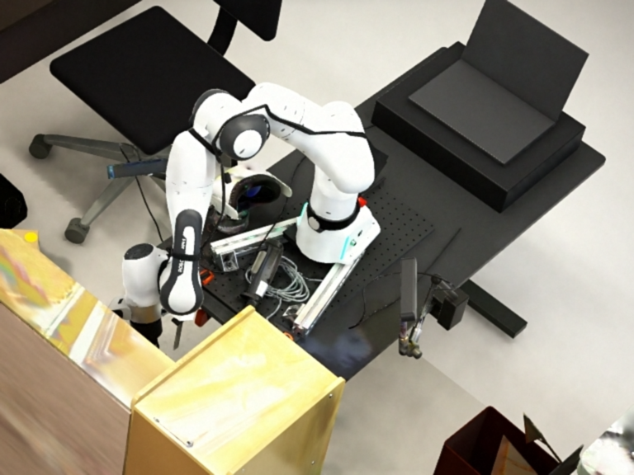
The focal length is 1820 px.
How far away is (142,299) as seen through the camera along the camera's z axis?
13.853 ft

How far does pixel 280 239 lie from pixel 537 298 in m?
1.30

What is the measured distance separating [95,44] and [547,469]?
72.87 inches

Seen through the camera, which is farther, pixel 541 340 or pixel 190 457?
pixel 541 340

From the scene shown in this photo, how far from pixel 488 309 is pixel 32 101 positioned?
1.61 m

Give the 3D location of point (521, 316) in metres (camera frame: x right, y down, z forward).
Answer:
(0.621, 0.240, 5.528)

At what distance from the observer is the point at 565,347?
547.2 cm

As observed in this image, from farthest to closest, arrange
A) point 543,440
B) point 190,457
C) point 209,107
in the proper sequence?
point 543,440 → point 209,107 → point 190,457

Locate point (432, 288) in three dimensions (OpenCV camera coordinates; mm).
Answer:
(259, 114, 4095)

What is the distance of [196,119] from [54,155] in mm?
1656

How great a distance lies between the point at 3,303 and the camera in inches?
157.78

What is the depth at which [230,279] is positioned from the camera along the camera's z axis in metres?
4.47

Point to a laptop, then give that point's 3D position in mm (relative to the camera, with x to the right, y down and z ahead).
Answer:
(537, 64), at (590, -463, 4871)

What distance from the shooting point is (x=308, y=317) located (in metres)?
4.39

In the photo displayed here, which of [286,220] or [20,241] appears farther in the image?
[286,220]

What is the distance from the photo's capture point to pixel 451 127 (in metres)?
4.82

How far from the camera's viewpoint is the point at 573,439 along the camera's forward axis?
5.25 meters

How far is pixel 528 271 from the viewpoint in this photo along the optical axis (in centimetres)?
565.5
